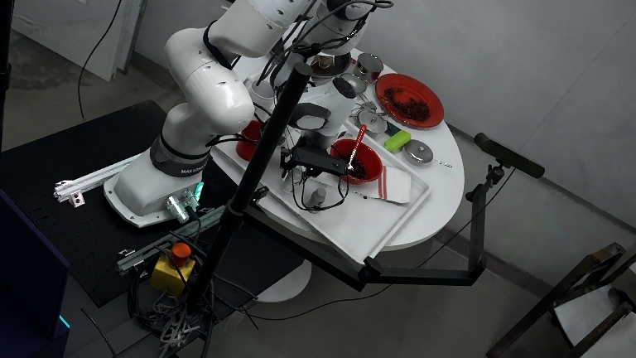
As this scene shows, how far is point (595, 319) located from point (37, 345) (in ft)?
6.673

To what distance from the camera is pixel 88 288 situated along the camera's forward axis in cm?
143.8

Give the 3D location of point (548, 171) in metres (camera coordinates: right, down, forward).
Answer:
(0.884, -0.030, 2.708)

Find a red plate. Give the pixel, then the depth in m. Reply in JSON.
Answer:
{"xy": [386, 80], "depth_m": 2.437}

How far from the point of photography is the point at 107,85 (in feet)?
9.777

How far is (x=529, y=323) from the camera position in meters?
2.644

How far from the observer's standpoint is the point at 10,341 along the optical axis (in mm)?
1192

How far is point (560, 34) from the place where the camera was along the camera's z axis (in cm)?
237.3

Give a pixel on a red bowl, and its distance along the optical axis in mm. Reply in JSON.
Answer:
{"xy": [372, 170], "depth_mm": 2074}

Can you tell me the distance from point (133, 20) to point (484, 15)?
140.6 cm

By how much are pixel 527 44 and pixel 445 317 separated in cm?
112.0

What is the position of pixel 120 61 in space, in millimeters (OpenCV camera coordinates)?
(-848, -503, 3035)

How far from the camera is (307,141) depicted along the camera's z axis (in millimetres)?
1760

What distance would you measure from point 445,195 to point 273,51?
2.309 feet

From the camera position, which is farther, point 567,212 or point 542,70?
point 567,212

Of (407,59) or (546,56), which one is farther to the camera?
(407,59)

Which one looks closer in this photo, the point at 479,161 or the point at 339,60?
the point at 339,60

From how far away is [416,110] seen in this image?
2.409 m

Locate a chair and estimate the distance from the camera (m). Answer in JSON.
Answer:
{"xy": [576, 319], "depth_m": 2.513}

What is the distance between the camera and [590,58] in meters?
2.389
